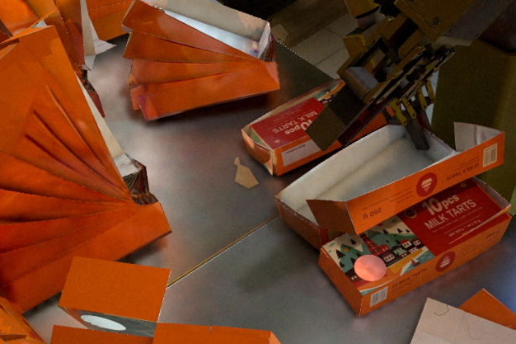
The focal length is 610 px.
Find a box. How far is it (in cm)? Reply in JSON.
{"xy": [390, 180], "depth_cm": 93.5}
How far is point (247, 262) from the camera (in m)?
0.884
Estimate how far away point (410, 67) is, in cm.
44.1
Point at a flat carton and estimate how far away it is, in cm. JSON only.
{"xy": [485, 300], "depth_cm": 76.7}
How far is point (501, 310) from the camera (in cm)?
75.4
